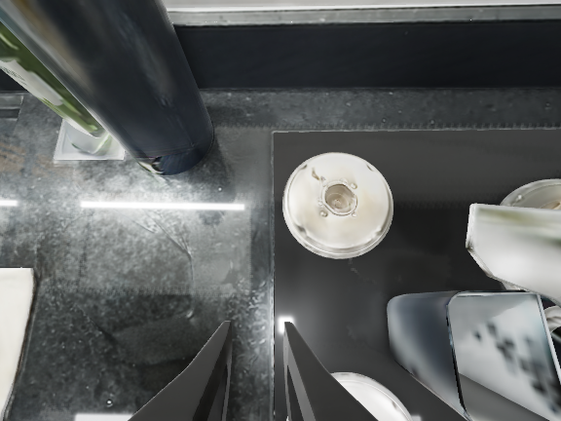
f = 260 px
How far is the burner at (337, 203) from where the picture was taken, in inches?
Its depth is about 12.7 in.
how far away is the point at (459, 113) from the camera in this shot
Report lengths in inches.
Its depth is about 14.7 in.
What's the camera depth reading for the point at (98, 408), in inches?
Around 10.1 in.
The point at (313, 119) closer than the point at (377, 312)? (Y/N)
N
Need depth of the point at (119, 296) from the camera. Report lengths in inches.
It's roughly 11.3 in from the lens.
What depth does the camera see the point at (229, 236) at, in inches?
I'd say 12.3 in.
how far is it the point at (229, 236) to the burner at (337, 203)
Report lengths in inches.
Approximately 5.4 in.
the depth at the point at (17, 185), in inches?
Estimated at 12.3 in.
